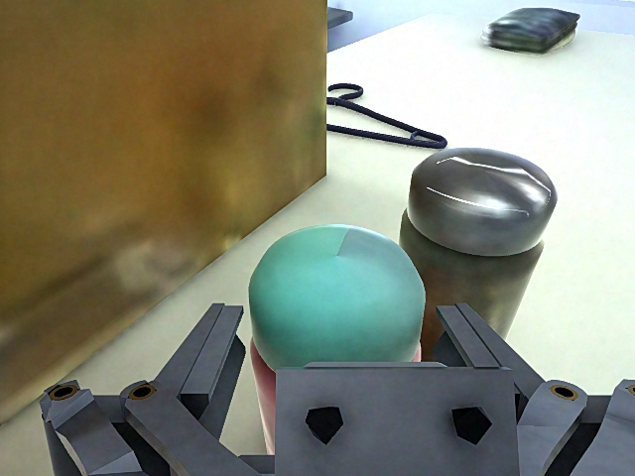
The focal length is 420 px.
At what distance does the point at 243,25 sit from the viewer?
0.329 meters

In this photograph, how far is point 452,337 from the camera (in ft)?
0.478

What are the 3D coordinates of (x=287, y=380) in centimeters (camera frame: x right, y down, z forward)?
(-0.3, 1.6, 4.8)

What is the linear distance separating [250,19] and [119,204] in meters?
0.176

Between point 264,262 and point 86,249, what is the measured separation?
6.72 inches

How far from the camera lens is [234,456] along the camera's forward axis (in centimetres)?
8.4

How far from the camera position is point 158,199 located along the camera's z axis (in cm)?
31.6

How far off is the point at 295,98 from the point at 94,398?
1.173ft

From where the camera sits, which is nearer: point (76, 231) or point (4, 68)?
point (4, 68)

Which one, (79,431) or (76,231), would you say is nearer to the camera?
(79,431)

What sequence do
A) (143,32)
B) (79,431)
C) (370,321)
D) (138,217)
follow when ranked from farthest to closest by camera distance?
(138,217) → (143,32) → (370,321) → (79,431)

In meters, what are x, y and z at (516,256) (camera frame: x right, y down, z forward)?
(0.095, 0.009, 0.203)

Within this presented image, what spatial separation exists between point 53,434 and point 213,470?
4.8 centimetres

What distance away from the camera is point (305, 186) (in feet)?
1.604

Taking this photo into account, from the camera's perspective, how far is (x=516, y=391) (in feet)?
0.373

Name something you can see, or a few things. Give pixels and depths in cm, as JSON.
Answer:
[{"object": "black clothes hanger", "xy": [435, 137], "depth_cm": 59.4}]

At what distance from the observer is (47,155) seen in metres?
0.239

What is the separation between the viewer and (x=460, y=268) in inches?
7.97
